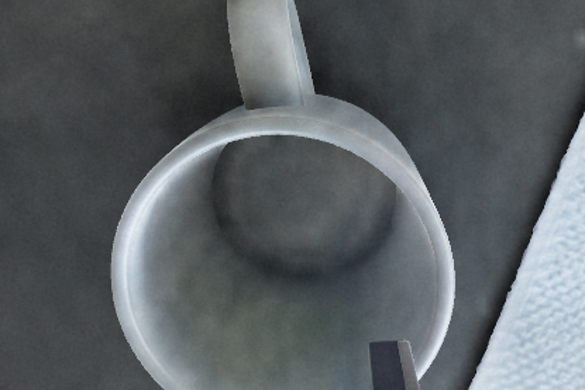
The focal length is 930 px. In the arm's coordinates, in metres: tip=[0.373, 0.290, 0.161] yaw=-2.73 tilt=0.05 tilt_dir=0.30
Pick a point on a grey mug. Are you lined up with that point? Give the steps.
Grey mug: pixel (295, 224)
Spot straight below the gripper: (447, 167)
Offset right in the image ≈ -0.057 m
Offset up in the image ≈ -0.020 m
Image right, in the arm's axes = (cos(yaw), sin(yaw)) = (cos(-2.73), sin(-2.73)) = (-0.916, -0.400)
Image up, in the arm's axes = (-sin(yaw), cos(yaw)) = (0.400, -0.916)
Move = offset right · image right + offset up · image up = -0.057 · (-0.916, -0.400) + (-0.020) · (0.400, -0.916) = (0.044, 0.041) m
New position = tip + move = (0.373, 0.290) + (0.044, 0.041) = (0.417, 0.331) m
Distance to move = √(0.044² + 0.041²) = 0.060 m
Lined up (within 0.02 m)? 0.060 ≥ 0.02, so no
